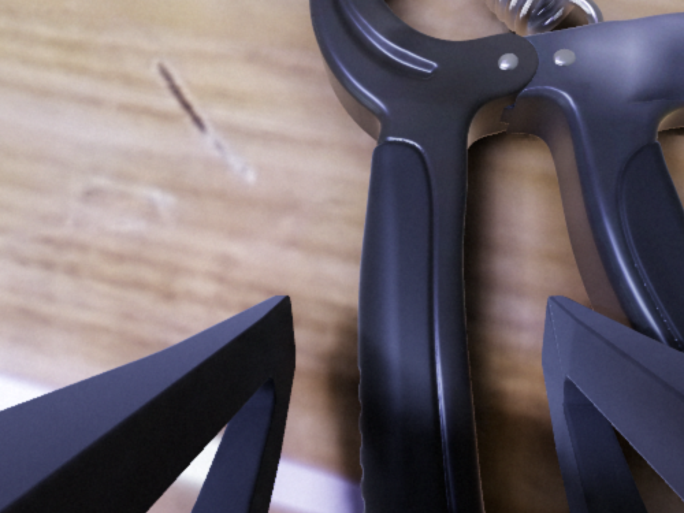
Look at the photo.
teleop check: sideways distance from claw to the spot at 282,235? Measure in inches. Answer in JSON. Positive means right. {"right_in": -1.1}
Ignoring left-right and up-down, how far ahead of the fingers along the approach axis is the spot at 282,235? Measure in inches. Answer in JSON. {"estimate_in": 0.9}
